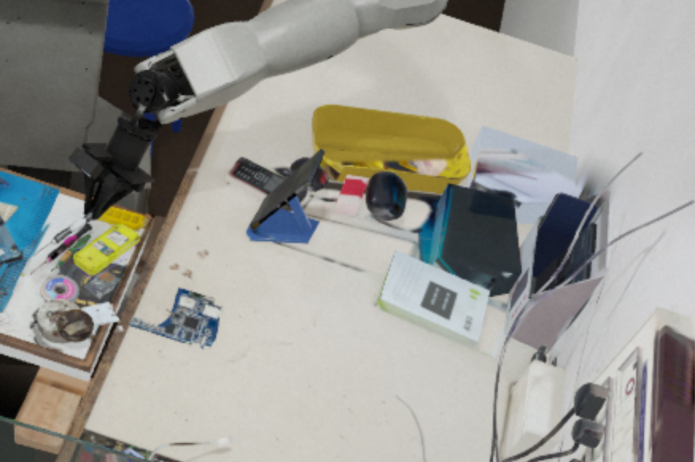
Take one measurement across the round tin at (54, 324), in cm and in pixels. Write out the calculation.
True size ≈ 6.9 cm
Opposite edges: (49, 341), (63, 298)
Size in pixels = √((63 - 49)² + (341 - 298)²) = 45 px
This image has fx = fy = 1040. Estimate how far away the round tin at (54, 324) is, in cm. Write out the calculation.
Depth = focal length × true size / size in pixels = 1040 × 6.9 / 45 = 159.5 cm
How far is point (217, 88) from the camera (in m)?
1.50
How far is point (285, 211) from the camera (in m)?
1.75
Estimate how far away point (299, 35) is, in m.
1.52
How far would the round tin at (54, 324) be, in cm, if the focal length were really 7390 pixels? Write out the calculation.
Depth = focal length × true size / size in pixels = 7390 × 6.9 / 45 = 1133.1 cm
